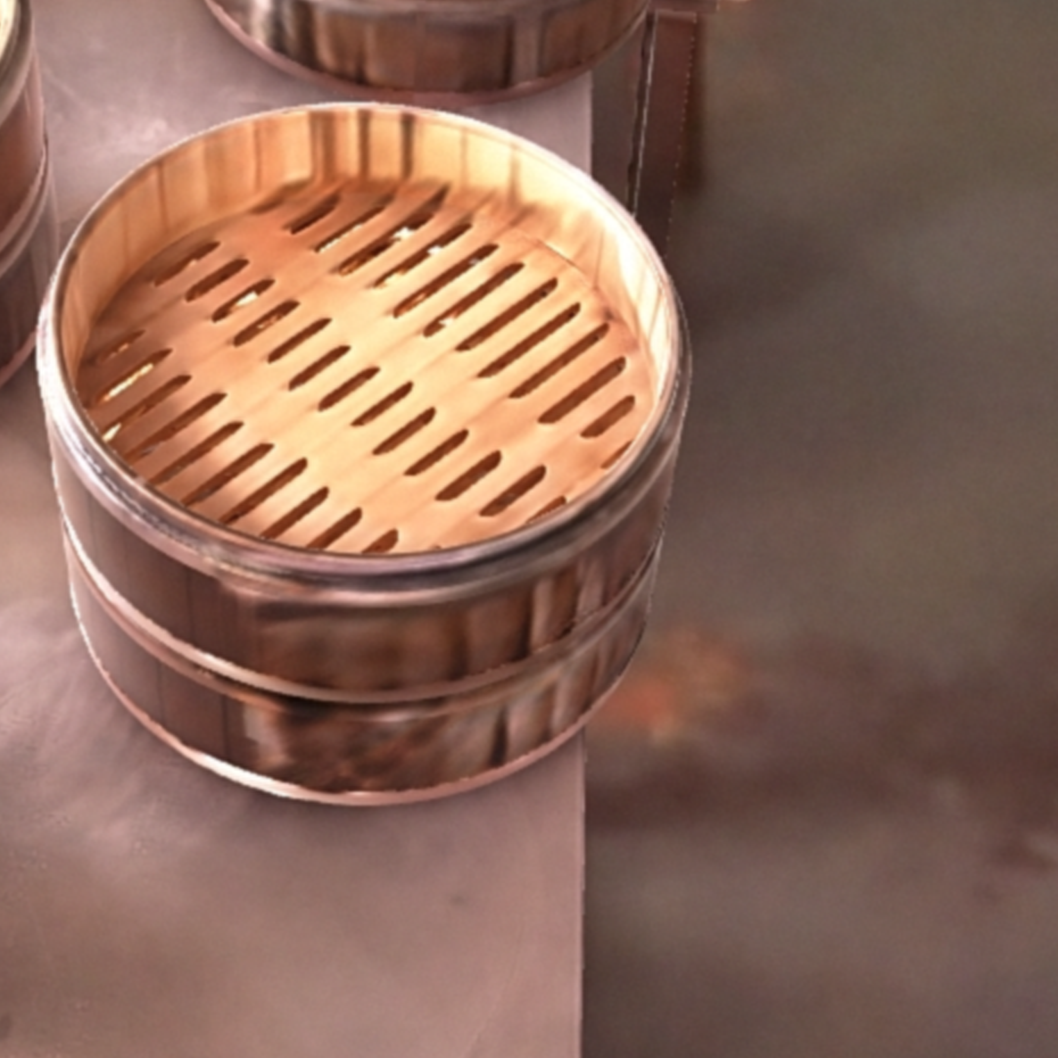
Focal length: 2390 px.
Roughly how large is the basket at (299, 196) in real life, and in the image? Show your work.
Actual span ≈ 20.2 cm
Edge pixels: (43, 402), (687, 402)
Apparent span = 687 − 43 = 644 px
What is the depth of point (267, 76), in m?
1.028
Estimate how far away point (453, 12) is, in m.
0.985
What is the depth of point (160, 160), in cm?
80.5
